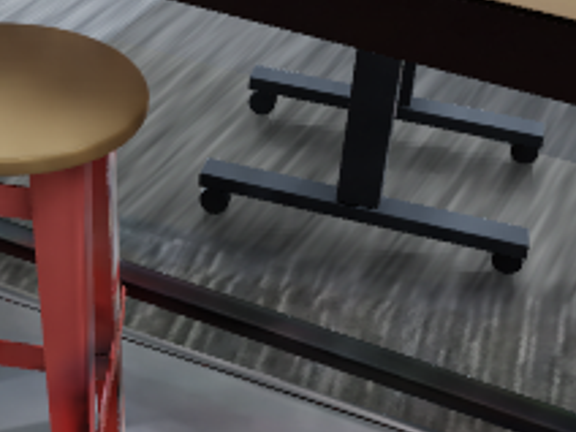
What is the distance between the surface at (194,373) and the surface at (77,302), measured point to point? Measure in m. Answer: approximately 0.72 meters
What's the distance to the surface at (77,302) from the camera position? Measure in m. Answer: approximately 1.73 meters
Distance between the surface at (539,340) and the surface at (302,161) please
Measure in m. Answer: approximately 0.65 meters
